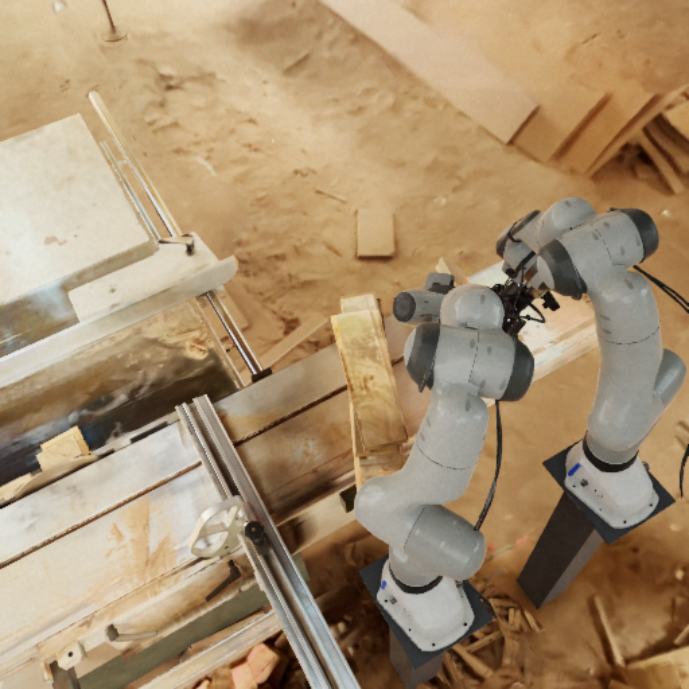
Query: please estimate depth for the surface at x=275, y=435
(Unit: cm)
Result: 175 cm
Query: How much distance separates the camera from the pale offcut block at x=71, y=448 (cm)?
Result: 172 cm
Query: Camera distance of the yellow brown plank at x=373, y=397 (cm)?
Result: 160 cm
Query: Let me know the depth of the surface at x=158, y=401. (Unit: cm)
Result: 182 cm
